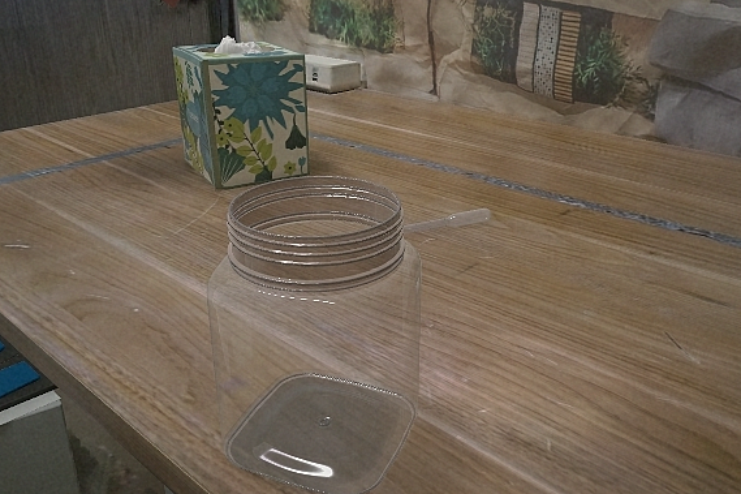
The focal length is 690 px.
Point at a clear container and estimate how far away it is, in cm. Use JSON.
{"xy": [280, 276], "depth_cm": 29.0}
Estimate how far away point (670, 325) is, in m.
0.464
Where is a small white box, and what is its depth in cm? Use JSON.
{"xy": [318, 78], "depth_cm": 116.1}
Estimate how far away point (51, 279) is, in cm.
52.9
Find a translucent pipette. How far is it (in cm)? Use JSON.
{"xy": [459, 217], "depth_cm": 61.8}
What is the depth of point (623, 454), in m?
0.348
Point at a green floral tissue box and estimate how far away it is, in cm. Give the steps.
Position in the image: (227, 127)
Endpoints: (239, 53), (246, 186)
Apparent size = √((246 - 239)² + (186 - 53)²) = 133 px
Physical size ≈ 13.6 cm
Depth = focal length × physical size / apparent size = 690 × 13.6 / 133 = 70.6 cm
